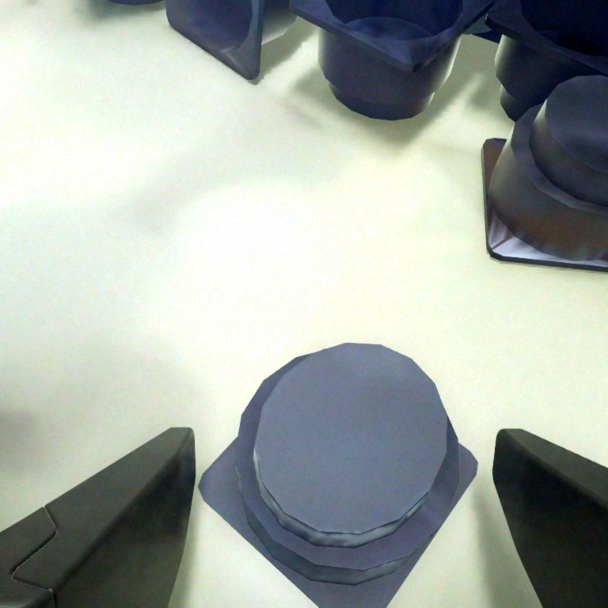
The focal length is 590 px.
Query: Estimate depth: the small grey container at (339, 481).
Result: Roughly 9.4 cm.
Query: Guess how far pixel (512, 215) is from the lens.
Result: Roughly 15.2 cm.
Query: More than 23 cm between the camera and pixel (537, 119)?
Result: No.
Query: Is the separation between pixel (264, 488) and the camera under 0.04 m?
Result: No.
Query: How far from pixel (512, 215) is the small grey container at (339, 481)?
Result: Roughly 9.1 cm.
